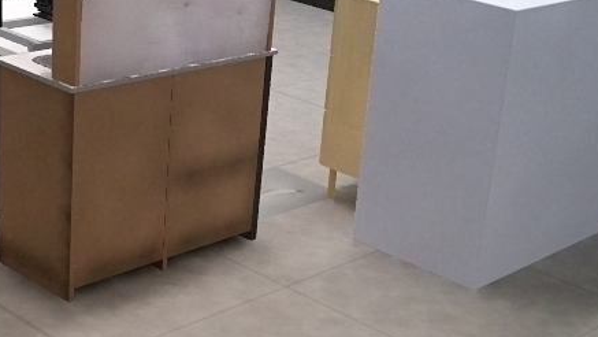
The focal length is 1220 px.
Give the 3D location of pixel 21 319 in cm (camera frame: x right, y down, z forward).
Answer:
(-62.3, 33.9, 271.1)

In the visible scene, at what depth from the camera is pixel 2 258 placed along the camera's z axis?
2.969 meters

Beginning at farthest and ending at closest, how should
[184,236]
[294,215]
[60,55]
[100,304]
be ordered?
[294,215] > [184,236] > [100,304] > [60,55]

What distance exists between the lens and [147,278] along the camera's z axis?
2969mm

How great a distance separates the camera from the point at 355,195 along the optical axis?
363.6cm

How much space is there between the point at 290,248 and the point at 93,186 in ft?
2.163

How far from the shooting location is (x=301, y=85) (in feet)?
15.424

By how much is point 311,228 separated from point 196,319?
26.09 inches

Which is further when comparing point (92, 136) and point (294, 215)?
point (294, 215)

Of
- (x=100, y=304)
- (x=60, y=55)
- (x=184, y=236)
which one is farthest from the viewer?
(x=184, y=236)

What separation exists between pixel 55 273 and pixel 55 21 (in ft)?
1.959

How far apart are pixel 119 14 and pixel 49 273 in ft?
2.091

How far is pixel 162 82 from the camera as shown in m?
2.832

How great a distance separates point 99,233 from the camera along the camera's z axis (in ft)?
9.260

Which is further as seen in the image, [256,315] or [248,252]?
[248,252]

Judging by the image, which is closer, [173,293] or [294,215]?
[173,293]

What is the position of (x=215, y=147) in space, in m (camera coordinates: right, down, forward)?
(-0.209, -0.053, 3.035)

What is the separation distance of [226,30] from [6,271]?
792mm

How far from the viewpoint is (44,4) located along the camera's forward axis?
10.441 feet

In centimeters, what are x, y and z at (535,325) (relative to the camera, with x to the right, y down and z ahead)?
(56.6, 37.5, 292.4)

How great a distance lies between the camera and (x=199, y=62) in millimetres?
2911

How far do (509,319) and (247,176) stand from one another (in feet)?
2.497

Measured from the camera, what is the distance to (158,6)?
2.752 metres
